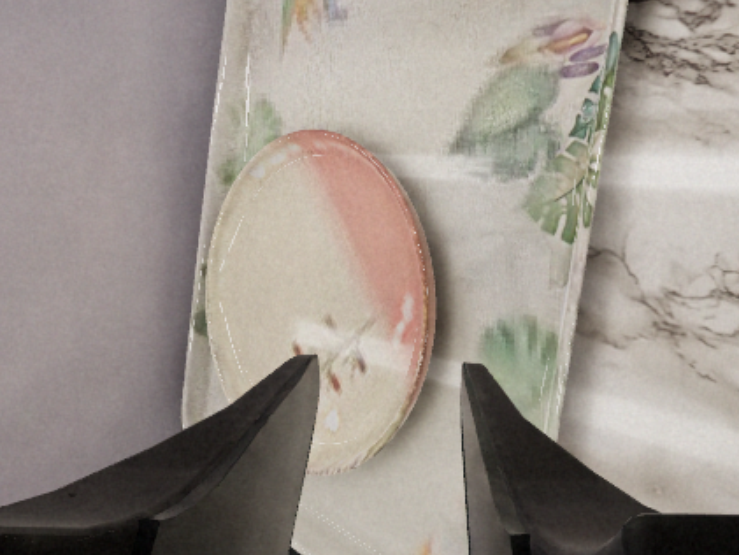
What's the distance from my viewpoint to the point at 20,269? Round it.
45 centimeters
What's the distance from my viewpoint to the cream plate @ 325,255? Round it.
42 centimeters
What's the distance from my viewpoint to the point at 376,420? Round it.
39 centimeters
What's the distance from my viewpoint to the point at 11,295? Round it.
45 centimeters
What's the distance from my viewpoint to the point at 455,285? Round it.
36 centimeters
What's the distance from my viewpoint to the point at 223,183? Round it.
50 centimeters
